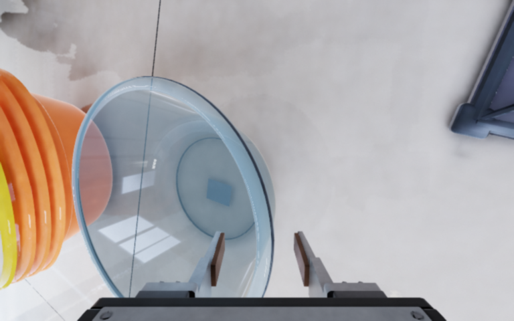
**So how far away from us is the spot at column 366, row 215 in this picture? Give it in cm. A rough figure will do. Say it as you would aloud.**
twenty-five centimetres

**What forward advance puts the fingertips level with the spot at column 491, row 136? Give it in cm. A rough figure will do. Say it as you would aloud.**
one centimetre

**5 centimetres forward along the gripper axis — would that still leave it short of the spot at column 403, row 61? Reply YES or NO.**
NO

